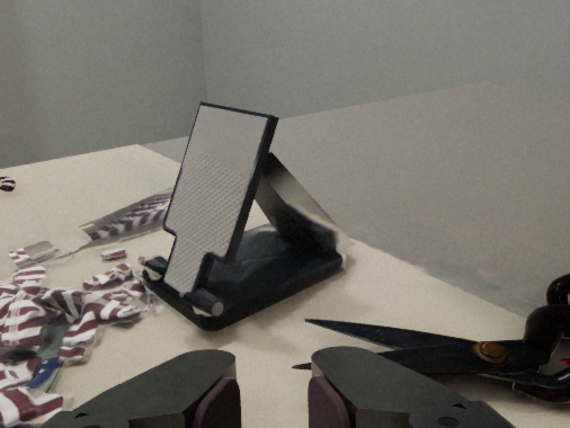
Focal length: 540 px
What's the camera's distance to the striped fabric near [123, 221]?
16.8 inches
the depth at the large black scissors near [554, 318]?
10.5 inches
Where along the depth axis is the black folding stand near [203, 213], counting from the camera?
11.8 inches
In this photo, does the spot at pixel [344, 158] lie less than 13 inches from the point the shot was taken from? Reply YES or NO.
NO
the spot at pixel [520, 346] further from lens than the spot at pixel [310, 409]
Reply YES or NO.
YES
